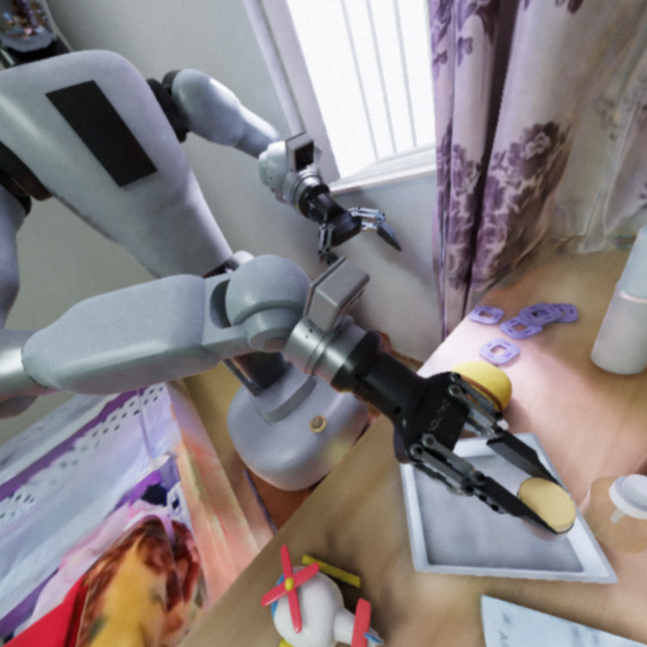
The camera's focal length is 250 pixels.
which farther point (559, 646) or point (397, 539): Point (397, 539)
the tall white bottle at pixel (639, 329) z-depth: 27 cm
nearer item, point (421, 600) vs point (350, 430): Point (421, 600)
depth reading for point (250, 146): 64 cm
